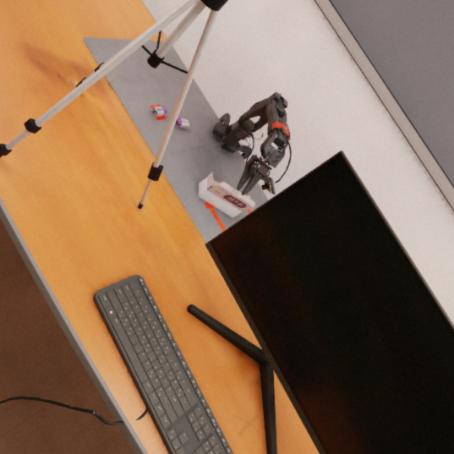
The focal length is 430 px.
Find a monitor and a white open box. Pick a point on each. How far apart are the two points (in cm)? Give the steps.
Monitor: at (421, 397), depth ≈ 73.0 cm
White open box: at (222, 199), depth ≈ 119.4 cm
Gap in the image plane ≈ 47.2 cm
Depth gap = 119.4 - 73.0 = 46.4 cm
Distance = sqrt(gap in the image plane^2 + depth gap^2) = sqrt(47.2^2 + 46.4^2) = 66.2 cm
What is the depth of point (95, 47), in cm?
119.6
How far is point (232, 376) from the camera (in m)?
0.978
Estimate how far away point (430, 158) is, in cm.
124.9
